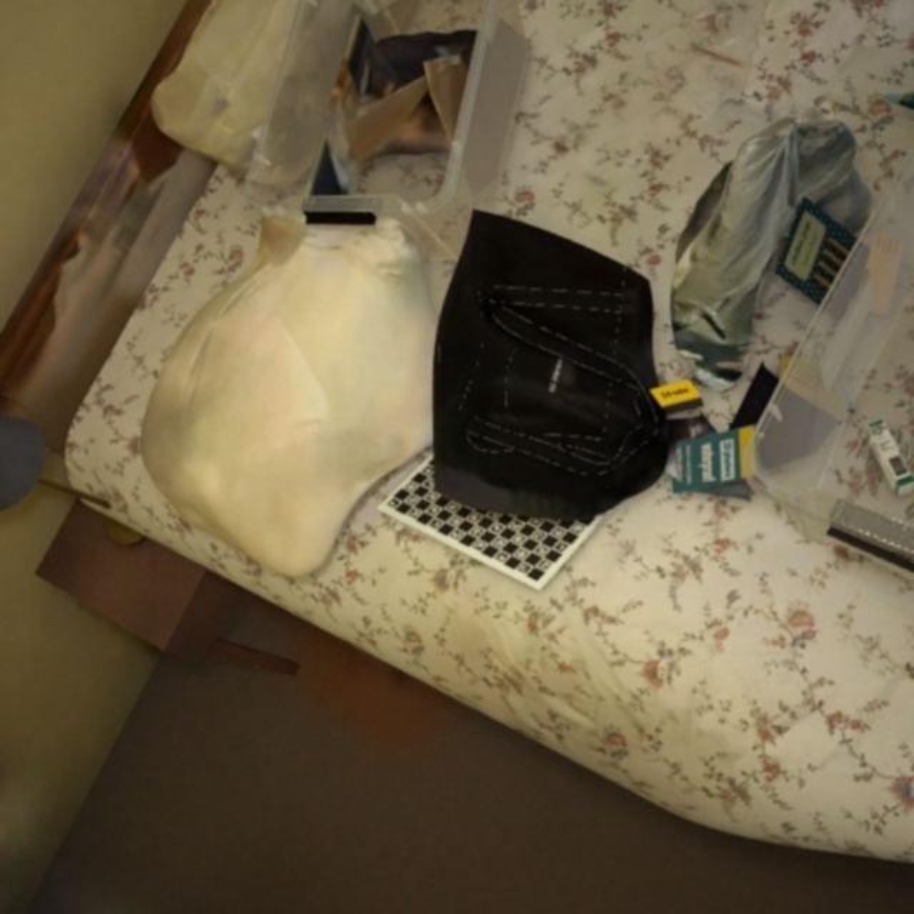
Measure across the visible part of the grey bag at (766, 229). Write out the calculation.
Physical span ≈ 38.6 cm
Endpoints: (674, 341), (849, 129)
Span in pixels = √((849 - 674)² + (341 - 129)²) = 275 px
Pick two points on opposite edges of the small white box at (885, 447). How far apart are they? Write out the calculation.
Physical span ≈ 11.0 cm
Endpoints: (872, 422), (908, 492)
Span in pixels = √((908 - 872)² + (492 - 422)²) = 79 px
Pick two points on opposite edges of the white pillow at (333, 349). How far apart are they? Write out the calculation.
Physical span ≈ 59.2 cm
Endpoints: (207, 532), (412, 235)
Span in pixels = √((412 - 207)² + (532 - 235)²) = 361 px
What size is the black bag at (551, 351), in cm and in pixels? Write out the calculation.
Physical span ≈ 44.8 cm
Endpoints: (551, 233), (551, 519)
Span in pixels = 519 - 233 = 286 px
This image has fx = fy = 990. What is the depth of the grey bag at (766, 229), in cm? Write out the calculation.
Distance = focal length × physical span / span in pixels = 990 × 38.6 / 275 = 139.0 cm
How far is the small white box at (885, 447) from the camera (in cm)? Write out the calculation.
Distance = focal length × physical span / span in pixels = 990 × 11.0 / 79 = 137.8 cm
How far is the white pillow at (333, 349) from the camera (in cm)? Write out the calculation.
Distance = focal length × physical span / span in pixels = 990 × 59.2 / 361 = 162.3 cm
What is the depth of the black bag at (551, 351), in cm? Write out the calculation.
Distance = focal length × physical span / span in pixels = 990 × 44.8 / 286 = 155.1 cm
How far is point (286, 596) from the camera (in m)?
1.784
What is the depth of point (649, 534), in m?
1.520
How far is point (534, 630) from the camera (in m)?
1.527
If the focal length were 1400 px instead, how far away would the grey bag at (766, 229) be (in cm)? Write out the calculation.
Distance = focal length × physical span / span in pixels = 1400 × 38.6 / 275 = 196.5 cm
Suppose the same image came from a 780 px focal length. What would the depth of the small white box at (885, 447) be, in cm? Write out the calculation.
Distance = focal length × physical span / span in pixels = 780 × 11.0 / 79 = 108.6 cm
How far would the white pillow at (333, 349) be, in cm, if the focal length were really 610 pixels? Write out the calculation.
Distance = focal length × physical span / span in pixels = 610 × 59.2 / 361 = 100.0 cm
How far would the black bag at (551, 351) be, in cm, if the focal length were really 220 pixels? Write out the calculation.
Distance = focal length × physical span / span in pixels = 220 × 44.8 / 286 = 34.5 cm
